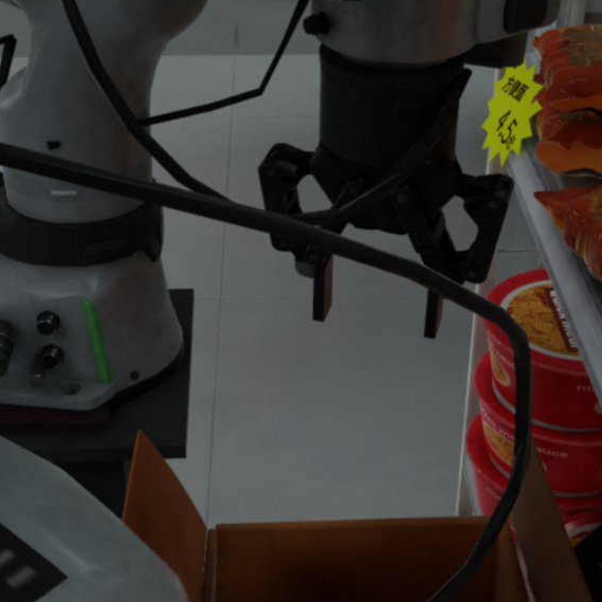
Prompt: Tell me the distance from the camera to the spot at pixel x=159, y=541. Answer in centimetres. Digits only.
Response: 86.5

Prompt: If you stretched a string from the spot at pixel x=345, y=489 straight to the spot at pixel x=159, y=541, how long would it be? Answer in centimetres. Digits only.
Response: 109.5

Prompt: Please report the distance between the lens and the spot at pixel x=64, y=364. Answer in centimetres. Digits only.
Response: 99.5

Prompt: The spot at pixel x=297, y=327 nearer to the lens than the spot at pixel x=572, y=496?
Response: No

